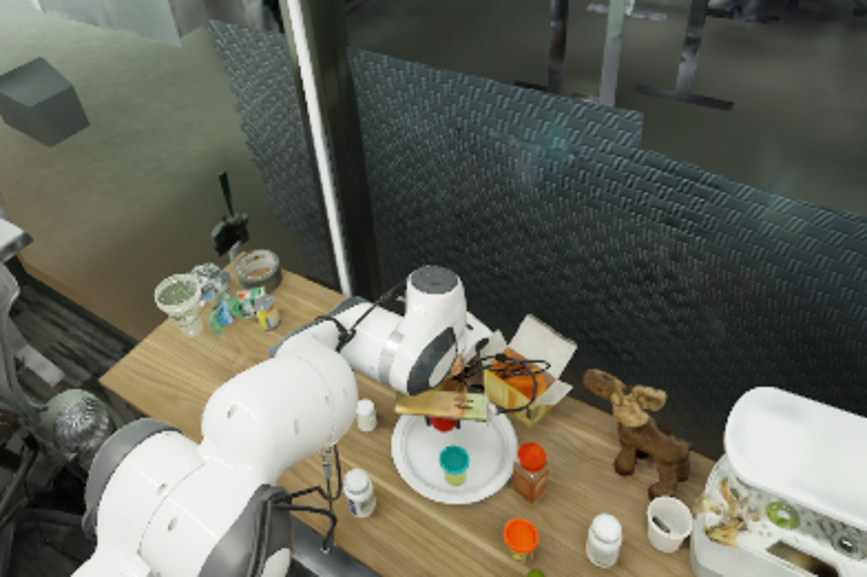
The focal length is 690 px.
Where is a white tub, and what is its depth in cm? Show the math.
Pixel: (677, 511)
Opposite edges: (671, 497), (671, 552)
Apparent span = 552 - 497 = 55 px
True span ≈ 7.8 cm
Distance = focal length · true span / apparent span = 690 · 7.8 / 55 = 97.9 cm
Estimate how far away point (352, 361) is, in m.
0.962
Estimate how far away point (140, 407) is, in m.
1.379
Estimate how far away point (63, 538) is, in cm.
232.4
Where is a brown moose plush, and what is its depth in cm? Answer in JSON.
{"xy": [638, 443], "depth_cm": 108.8}
